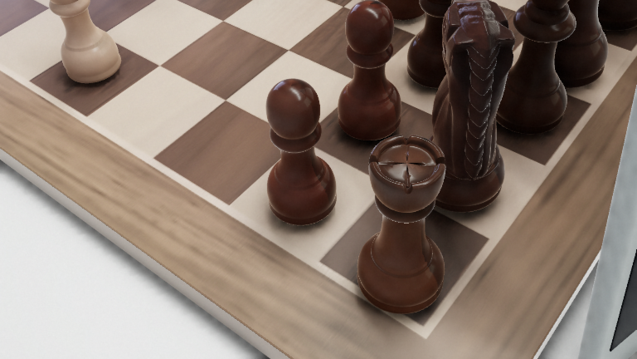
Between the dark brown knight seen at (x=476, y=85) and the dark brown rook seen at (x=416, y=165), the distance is 3.2 cm.
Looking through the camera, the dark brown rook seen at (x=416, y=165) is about 16.6 cm away.
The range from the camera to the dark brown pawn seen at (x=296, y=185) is 21.1 cm.
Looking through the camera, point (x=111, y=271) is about 23.1 cm away.
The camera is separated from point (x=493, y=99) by 18.8 cm.
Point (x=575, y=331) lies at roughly 20.5 cm from the camera.
